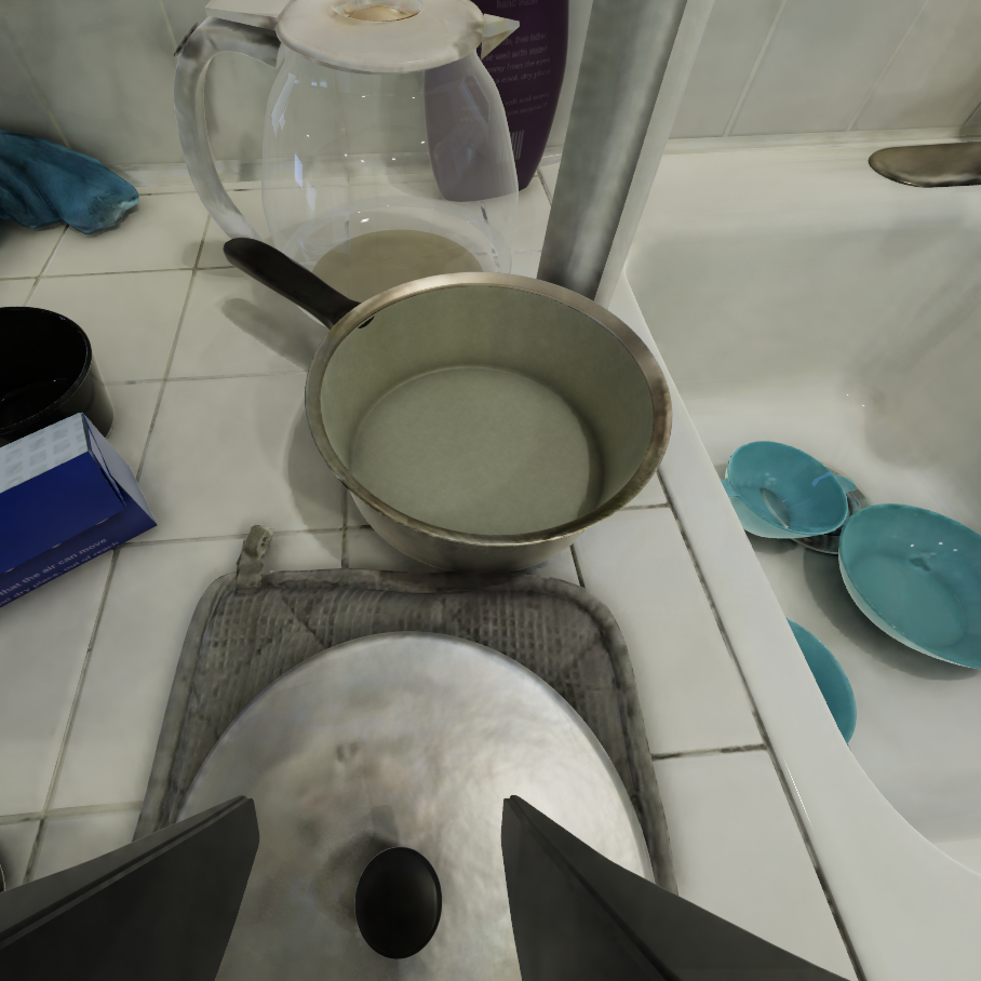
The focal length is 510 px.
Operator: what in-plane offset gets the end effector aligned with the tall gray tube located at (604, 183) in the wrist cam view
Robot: In its own frame, the gripper should go toward the tall gray tube by 8.9 centimeters to the right and 13.6 centimeters up.
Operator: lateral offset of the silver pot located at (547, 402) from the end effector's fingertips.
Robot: In the left-right direction, the silver pot located at (547, 402) is displaced from the claw by 7.9 centimeters to the right.
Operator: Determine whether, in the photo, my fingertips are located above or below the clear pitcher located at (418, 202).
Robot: The fingertips appear below the clear pitcher located at (418, 202) in the photo.
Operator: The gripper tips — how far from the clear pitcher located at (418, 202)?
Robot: From the end effector fingertips to the clear pitcher it is 25.2 centimeters.
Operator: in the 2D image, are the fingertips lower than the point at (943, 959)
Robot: No.
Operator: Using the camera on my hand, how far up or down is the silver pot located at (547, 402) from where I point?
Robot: In the gripper's frame, the silver pot located at (547, 402) sits relative to its pointing line, up or down, at 3.0 centimeters up.
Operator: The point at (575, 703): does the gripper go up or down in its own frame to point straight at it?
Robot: For pointing at the point at (575, 703), the required vertical shift in the tool frame is down.
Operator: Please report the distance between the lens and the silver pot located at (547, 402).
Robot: Looking through the camera, the silver pot located at (547, 402) is about 29.6 centimeters away.
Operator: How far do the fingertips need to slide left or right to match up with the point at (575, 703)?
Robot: Centering the tool tip on the point at (575, 703) calls for a sideways translation of 6.7 centimeters to the right.
